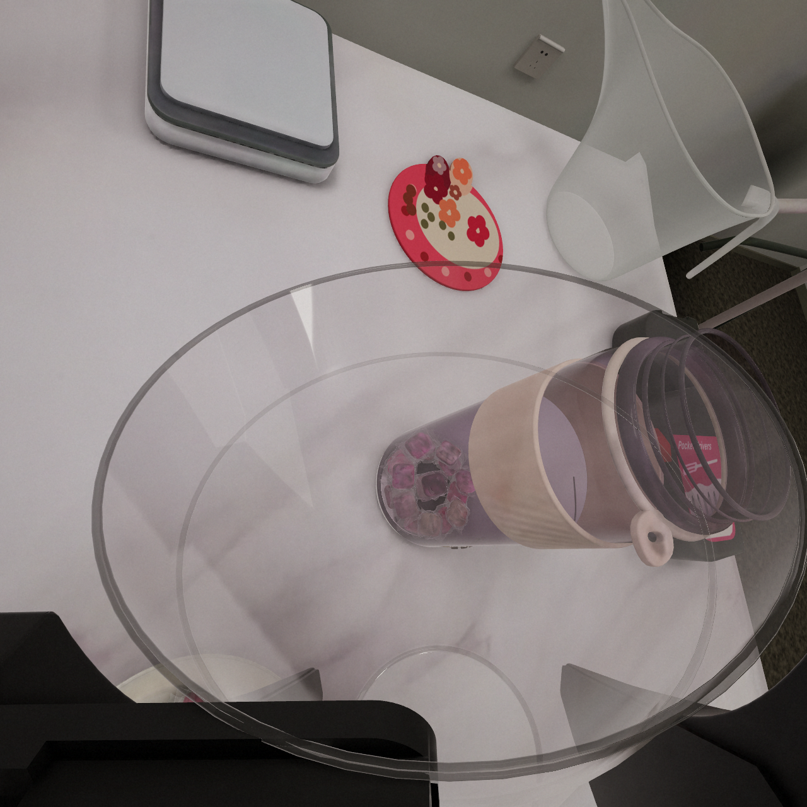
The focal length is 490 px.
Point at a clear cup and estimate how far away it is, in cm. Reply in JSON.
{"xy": [252, 496], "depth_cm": 9.9}
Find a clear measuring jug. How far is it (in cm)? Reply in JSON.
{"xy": [669, 143], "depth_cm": 33.8}
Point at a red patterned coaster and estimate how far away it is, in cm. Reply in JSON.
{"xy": [427, 203], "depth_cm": 40.0}
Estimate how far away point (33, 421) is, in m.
0.232
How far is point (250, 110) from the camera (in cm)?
30.7
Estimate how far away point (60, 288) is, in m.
0.252
